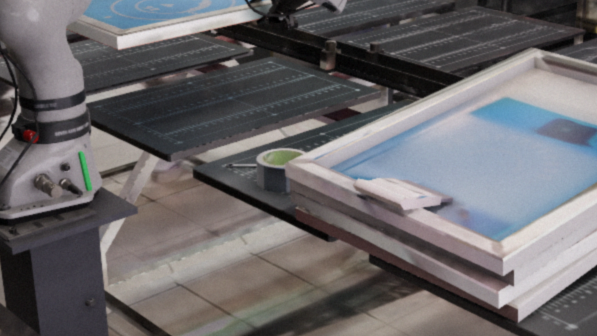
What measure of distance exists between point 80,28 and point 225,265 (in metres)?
1.515

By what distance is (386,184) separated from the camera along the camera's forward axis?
1.657 metres

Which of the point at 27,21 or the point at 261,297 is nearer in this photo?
the point at 27,21

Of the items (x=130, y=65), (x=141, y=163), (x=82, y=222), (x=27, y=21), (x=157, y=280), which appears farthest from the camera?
(x=157, y=280)

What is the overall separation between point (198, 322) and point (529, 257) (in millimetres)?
1767

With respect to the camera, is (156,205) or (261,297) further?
(156,205)

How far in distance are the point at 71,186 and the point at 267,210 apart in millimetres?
347

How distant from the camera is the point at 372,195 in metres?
1.623

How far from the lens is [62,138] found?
180.9cm

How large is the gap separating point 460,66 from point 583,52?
0.345 meters

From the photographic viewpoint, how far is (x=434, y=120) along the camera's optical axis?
76.65 inches

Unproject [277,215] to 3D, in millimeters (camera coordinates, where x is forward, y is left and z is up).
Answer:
(1889, 37, -84)

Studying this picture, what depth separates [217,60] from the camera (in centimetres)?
274.9

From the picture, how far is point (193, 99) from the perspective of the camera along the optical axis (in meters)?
2.448

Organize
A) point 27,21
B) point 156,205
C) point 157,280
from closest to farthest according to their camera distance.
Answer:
point 27,21 < point 157,280 < point 156,205

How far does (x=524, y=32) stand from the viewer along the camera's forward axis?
295.1cm

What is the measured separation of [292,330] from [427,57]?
89.8cm

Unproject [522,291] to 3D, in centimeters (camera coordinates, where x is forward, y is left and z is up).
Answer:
(153.1, -32.1, -17.7)

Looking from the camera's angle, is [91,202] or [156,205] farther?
[156,205]

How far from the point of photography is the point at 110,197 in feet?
6.263

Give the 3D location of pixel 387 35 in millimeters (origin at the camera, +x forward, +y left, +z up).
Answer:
(2939, -245, 364)

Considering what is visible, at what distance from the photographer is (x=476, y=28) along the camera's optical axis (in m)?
2.997

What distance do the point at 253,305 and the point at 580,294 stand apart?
5.680 feet
